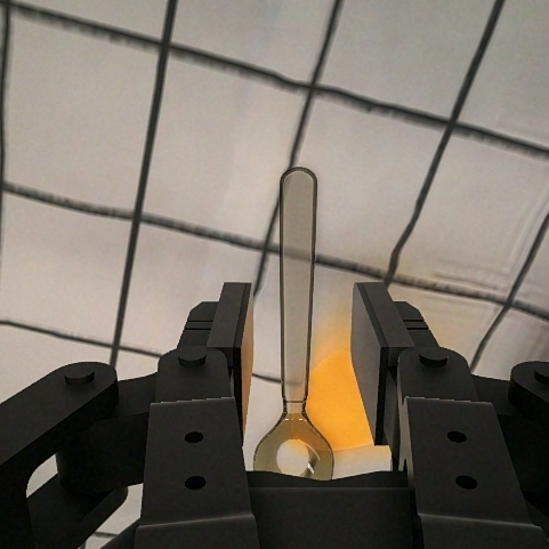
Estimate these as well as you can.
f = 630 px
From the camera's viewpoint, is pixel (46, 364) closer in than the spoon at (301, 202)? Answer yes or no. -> No.
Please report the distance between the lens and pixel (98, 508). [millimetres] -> Approx. 106 mm.
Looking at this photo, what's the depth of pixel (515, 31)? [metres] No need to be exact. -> Approx. 0.15 m.
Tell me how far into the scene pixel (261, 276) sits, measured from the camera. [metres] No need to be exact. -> Approx. 0.19 m.
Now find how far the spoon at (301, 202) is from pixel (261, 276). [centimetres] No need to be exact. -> Approx. 3 cm.
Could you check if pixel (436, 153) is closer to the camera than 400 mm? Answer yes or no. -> Yes.
